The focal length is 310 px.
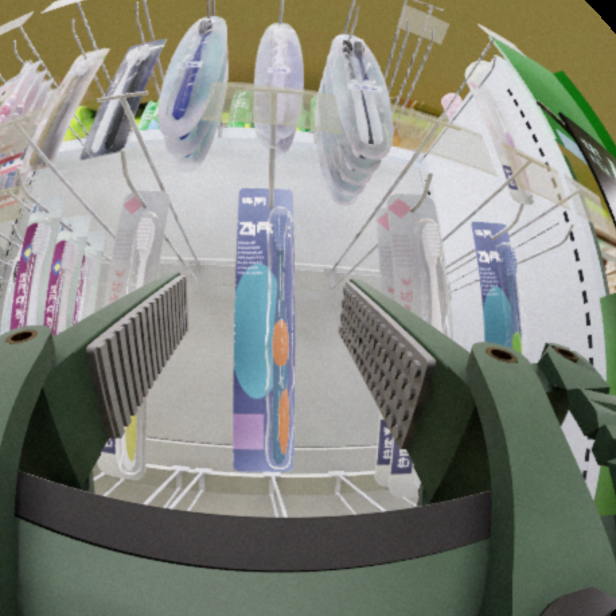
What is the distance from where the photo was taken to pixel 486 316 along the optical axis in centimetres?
26.0

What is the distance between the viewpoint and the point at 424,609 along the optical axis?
1.3 centimetres

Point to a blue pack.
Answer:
(262, 241)

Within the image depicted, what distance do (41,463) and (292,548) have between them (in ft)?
0.163

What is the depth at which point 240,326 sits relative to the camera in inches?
8.61

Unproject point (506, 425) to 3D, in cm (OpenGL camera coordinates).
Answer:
(2.1, -1.2, -2.7)

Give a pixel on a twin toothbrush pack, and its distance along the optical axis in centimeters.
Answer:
(367, 78), 28.6 centimeters

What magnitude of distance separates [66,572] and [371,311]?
85 mm

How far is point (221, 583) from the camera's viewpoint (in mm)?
14

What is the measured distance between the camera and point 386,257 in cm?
25.6

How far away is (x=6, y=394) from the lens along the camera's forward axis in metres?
0.021

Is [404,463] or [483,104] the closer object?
[404,463]

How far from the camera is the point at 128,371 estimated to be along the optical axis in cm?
5.9

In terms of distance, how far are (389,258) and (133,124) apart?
227mm

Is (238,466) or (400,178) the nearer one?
(238,466)

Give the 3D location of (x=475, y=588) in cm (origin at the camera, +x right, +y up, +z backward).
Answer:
(1.3, -2.0, -1.4)

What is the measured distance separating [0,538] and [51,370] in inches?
1.28

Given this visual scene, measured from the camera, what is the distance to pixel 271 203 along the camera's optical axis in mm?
230

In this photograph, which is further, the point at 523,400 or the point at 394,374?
the point at 394,374
